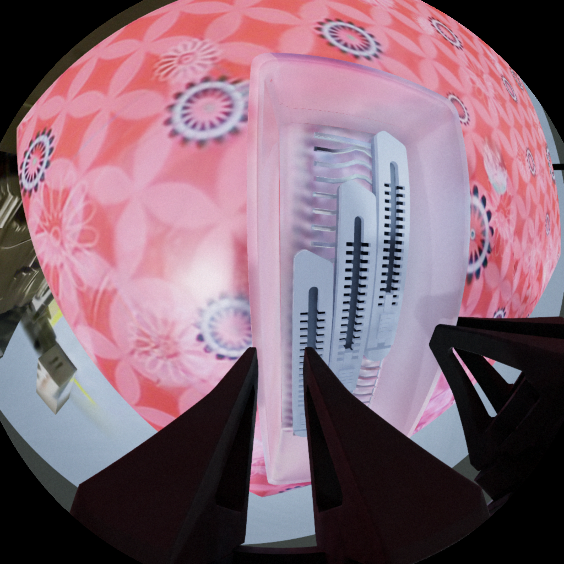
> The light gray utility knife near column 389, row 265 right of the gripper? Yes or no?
Yes
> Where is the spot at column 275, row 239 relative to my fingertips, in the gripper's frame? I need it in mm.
It's 3 millimetres to the left, 35 millimetres up and 51 millimetres forward.
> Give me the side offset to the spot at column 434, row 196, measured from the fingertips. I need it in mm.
Estimate: 93 millimetres to the right.
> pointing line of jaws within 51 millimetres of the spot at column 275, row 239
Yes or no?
Yes
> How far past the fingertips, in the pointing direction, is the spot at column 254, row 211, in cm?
Estimated 1.8 centimetres.
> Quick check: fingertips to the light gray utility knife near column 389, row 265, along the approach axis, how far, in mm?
Close to 55 millimetres.
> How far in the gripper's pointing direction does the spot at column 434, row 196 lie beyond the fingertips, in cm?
About 5.2 centimetres.
